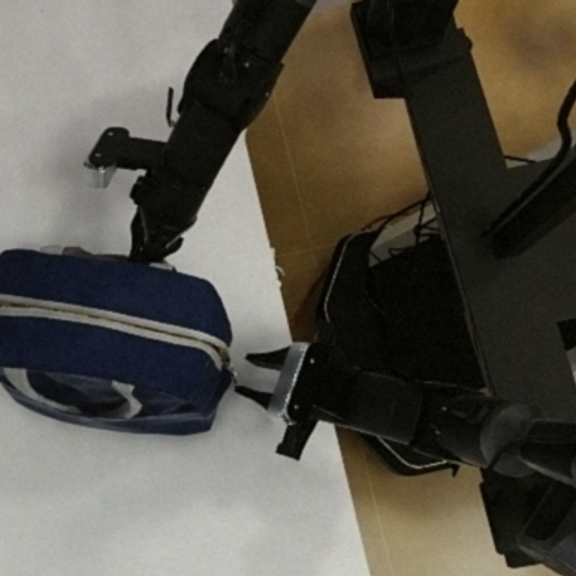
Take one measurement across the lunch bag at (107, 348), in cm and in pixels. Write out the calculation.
Physical span ≈ 19.3 cm
Opposite edges: (96, 429), (122, 254)
Span in the image = √((122 − 96)² + (429 − 254)²) = 177 px
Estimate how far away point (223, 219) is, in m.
0.847
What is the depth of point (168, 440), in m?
0.804
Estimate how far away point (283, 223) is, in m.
1.641
